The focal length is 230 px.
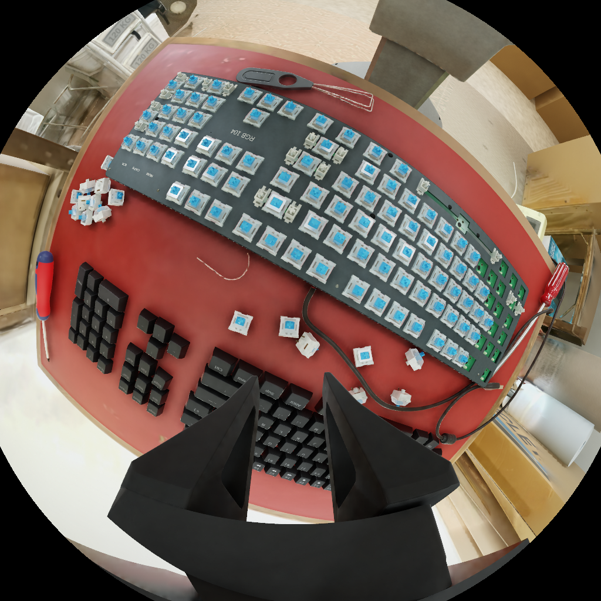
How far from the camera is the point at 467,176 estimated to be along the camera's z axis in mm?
164

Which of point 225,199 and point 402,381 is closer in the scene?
point 225,199

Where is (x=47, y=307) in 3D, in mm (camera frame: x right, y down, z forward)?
(-318, 9, 163)

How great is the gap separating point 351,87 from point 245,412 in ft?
0.859

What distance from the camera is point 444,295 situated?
16.2cm

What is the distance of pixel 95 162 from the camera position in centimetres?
14.8

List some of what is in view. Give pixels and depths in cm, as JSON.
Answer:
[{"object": "keyboard plate", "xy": [283, 160], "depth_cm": 14.2}, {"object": "usb cable", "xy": [443, 439], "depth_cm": 20.2}]

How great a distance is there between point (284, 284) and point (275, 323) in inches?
1.25

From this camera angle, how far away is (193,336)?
0.599ft

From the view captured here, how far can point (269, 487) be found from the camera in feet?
0.714

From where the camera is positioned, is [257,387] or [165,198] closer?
[257,387]

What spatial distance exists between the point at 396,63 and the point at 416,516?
0.490 meters

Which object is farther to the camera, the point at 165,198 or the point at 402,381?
the point at 402,381

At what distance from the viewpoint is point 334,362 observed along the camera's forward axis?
0.190 meters

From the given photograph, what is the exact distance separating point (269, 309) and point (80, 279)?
0.205m

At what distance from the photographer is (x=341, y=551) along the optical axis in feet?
0.077

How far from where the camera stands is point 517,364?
0.666 ft

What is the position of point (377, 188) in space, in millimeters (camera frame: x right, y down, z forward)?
(56, -82, 148)
